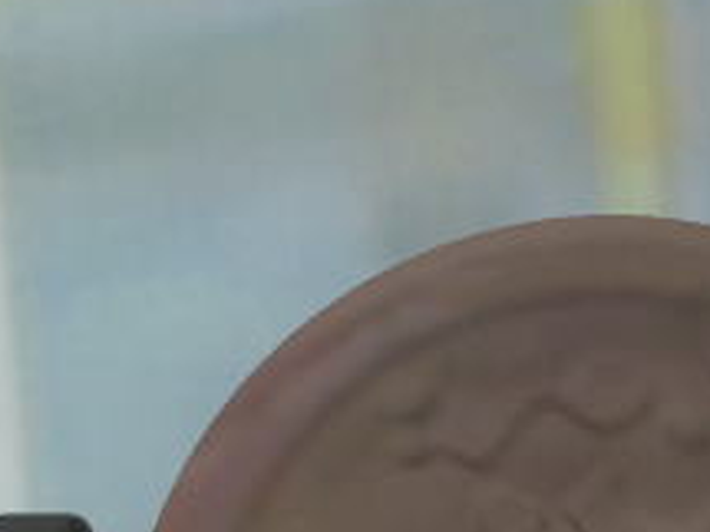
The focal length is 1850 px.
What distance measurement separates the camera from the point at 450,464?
84 millimetres

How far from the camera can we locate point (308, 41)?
170mm

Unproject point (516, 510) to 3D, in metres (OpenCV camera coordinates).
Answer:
(0.007, 0.011, 0.083)

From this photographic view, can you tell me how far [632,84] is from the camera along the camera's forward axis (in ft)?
0.54

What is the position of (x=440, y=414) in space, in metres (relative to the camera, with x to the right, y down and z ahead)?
(0.004, 0.007, 0.085)

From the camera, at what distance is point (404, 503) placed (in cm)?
8.4

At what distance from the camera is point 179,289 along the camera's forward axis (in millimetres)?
171

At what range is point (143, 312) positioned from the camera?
171 millimetres

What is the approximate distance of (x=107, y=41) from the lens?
172 millimetres

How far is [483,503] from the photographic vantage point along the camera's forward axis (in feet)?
0.27

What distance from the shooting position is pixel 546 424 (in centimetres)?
8.4
